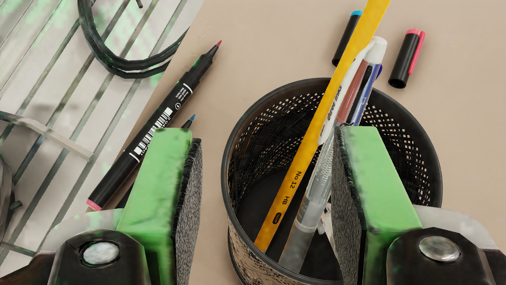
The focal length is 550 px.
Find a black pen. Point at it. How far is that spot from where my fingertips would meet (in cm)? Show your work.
Where the fingertips would meet: at (267, 174), depth ≈ 11.6 cm
Black pen: at (96, 195), depth ≈ 29.2 cm
Ahead = object depth - fingertip depth = 29.2 - 11.6 = 17.6 cm
Right of the fingertips ≈ -8.5 cm
Down from the fingertips ≈ 2.1 cm
Total distance = √(ahead² + right² + down²) = √(17.6² + (-8.5)² + 2.1²) = 19.7 cm
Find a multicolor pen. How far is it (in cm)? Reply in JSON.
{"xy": [348, 93], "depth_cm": 21.4}
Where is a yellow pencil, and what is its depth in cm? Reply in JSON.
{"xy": [361, 39], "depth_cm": 19.9}
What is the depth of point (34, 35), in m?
0.512
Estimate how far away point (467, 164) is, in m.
0.313
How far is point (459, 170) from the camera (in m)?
0.312
